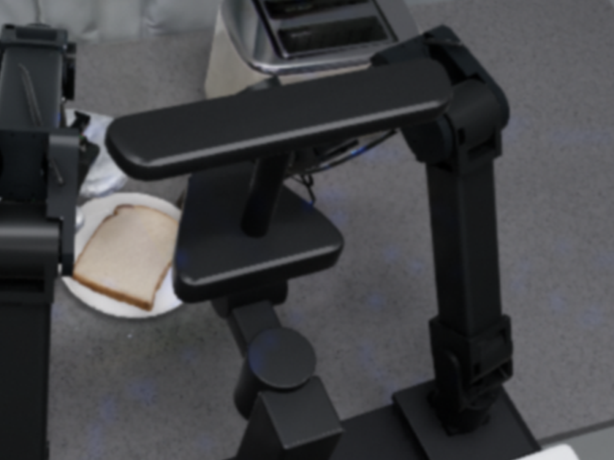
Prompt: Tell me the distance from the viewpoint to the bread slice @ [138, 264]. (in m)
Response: Approximately 1.44 meters.

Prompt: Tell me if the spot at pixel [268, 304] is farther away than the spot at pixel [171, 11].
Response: No.

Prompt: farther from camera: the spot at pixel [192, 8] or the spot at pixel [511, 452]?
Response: The spot at pixel [192, 8].

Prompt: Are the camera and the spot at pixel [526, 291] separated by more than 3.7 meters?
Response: No.

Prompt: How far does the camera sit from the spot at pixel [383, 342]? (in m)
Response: Approximately 1.48 meters.

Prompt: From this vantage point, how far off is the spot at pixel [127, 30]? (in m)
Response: Approximately 1.69 meters.

